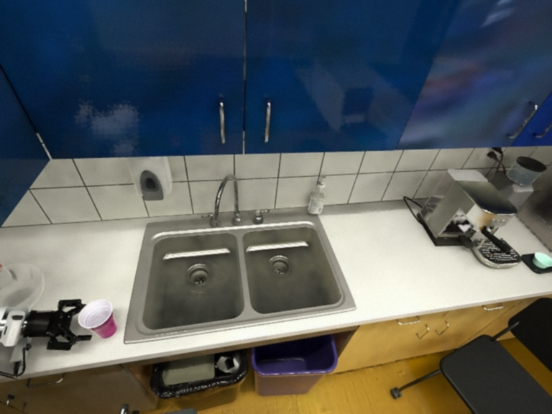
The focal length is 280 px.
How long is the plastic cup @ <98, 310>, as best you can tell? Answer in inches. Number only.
4.9
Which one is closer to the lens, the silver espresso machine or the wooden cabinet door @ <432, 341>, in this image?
silver espresso machine
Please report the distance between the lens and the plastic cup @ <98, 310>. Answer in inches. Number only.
35.4
